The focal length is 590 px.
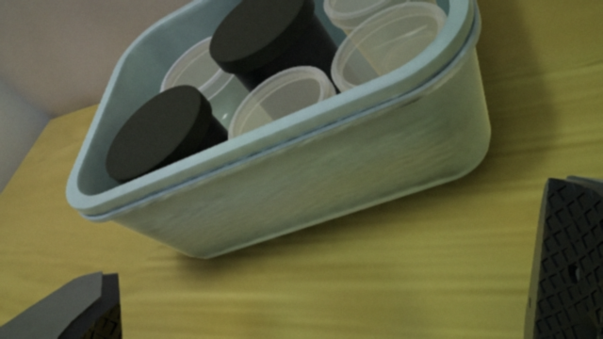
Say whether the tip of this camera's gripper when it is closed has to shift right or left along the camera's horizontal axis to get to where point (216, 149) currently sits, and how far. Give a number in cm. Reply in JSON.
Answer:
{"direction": "left", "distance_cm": 4.0}

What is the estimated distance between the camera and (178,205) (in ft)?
0.92

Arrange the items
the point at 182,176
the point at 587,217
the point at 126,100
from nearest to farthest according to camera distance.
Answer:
the point at 587,217, the point at 182,176, the point at 126,100

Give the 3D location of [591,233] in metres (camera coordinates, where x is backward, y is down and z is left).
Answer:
(-0.070, 0.008, -0.035)

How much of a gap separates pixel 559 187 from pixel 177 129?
229mm

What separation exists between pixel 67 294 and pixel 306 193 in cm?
19.6

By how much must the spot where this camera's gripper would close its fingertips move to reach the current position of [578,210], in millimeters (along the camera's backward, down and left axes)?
(32, -19, -31)

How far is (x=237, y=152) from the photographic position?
24.3 centimetres

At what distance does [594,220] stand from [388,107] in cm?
15.3

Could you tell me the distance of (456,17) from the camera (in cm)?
21.6

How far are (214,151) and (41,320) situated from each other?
17.4cm

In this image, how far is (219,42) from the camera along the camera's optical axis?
319 millimetres

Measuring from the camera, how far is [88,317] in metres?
0.08

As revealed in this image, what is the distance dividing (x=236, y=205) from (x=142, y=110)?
81 mm

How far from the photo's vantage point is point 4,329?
0.07 meters

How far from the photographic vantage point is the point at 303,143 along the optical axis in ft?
0.78

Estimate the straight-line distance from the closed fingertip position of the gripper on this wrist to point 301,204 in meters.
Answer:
0.18

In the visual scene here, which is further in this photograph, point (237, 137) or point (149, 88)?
point (149, 88)

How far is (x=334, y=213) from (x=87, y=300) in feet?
0.71

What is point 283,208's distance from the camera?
0.29 metres

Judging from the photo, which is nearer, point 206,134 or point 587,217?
point 587,217

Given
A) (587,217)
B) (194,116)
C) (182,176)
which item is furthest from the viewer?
(194,116)

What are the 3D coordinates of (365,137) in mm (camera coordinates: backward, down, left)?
(-241, -13, -26)

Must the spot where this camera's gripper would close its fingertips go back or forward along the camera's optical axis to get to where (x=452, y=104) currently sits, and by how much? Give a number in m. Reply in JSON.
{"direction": "forward", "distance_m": 0.128}

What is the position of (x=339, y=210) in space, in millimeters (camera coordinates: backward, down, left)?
(-292, 20, -19)

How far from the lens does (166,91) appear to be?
0.32 metres

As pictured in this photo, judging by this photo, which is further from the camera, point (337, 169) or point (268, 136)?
point (337, 169)
